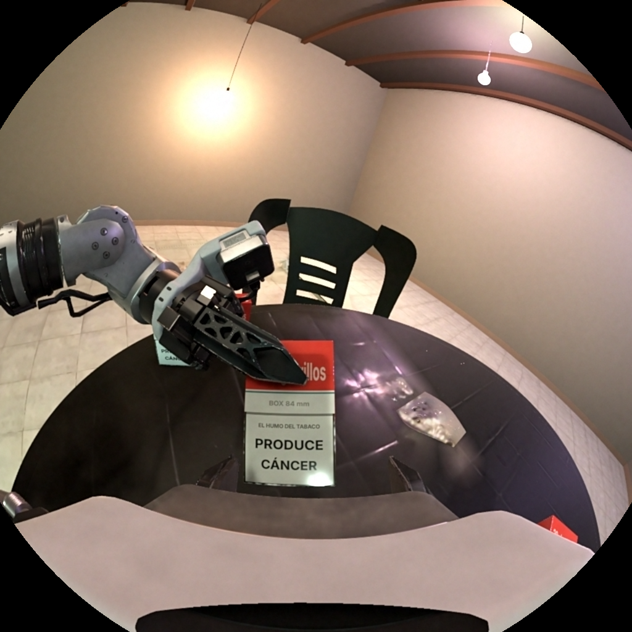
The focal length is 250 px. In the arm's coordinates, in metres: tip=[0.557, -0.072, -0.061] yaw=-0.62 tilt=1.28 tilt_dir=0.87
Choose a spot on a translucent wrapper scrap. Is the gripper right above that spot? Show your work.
Translucent wrapper scrap: pixel (444, 422)
Going straight down, the gripper lands at: (303, 474)
Gap right in the image ≈ 0.240 m
Gap up in the image ≈ 0.135 m
Image right, in the arm's axes = (cos(yaw), sin(yaw)) = (cos(-0.62), sin(-0.62)) = (0.814, -0.581)
Image up, in the arm's axes = (-sin(yaw), cos(yaw)) = (0.581, 0.814)
Move = gap right * image right + gap up * image up = 0.240 * (0.814, -0.581) + 0.135 * (0.581, 0.814) = (0.274, -0.030) m
Goal = tip + move = (0.557, -0.072) + (0.274, -0.030) = (0.831, -0.102) m
Length of the move = sqrt(0.274^2 + (-0.030)^2) = 0.276 m
Lined up (within 0.02 m)? 0.276 >= 0.02, so no
